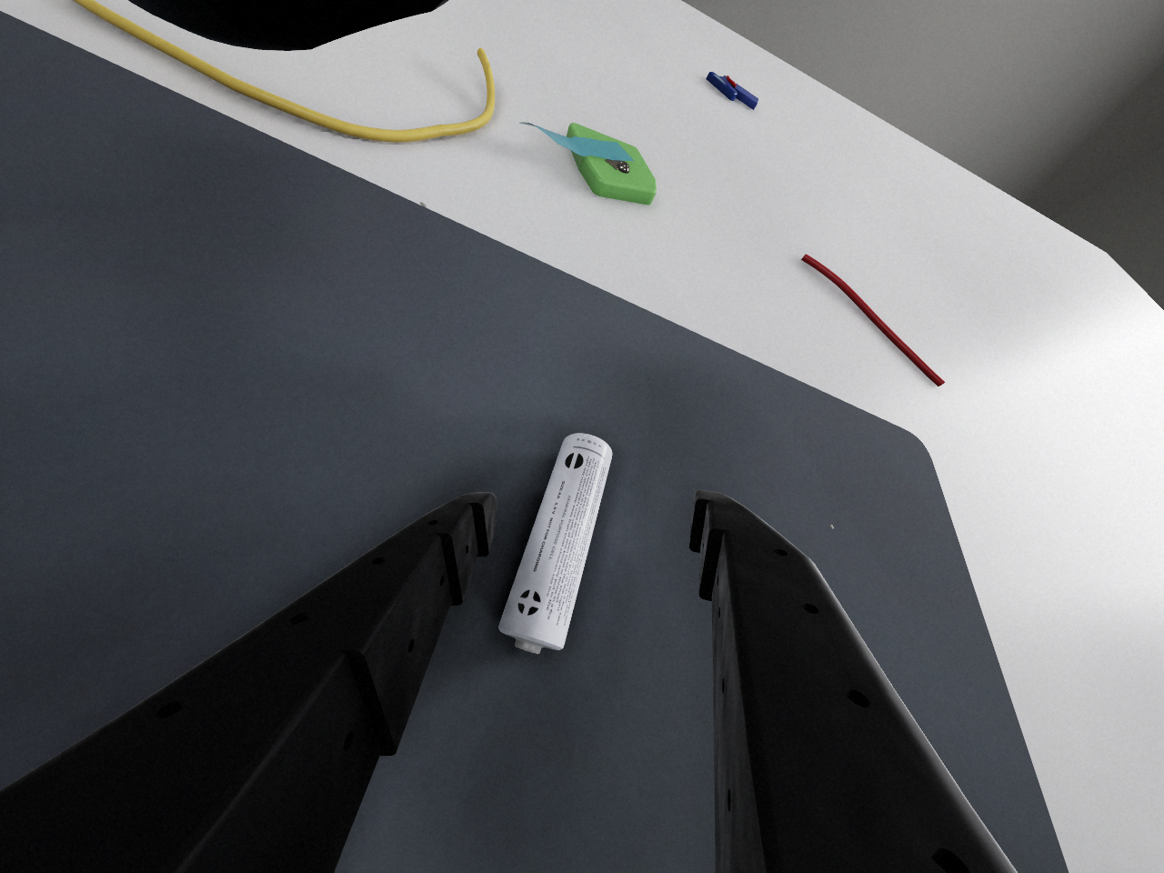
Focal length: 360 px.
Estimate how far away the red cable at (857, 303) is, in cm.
19.8
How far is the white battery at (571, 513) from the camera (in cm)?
8.0
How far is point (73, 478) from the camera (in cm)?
7.0
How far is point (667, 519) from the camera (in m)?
0.107
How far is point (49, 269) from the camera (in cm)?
8.5
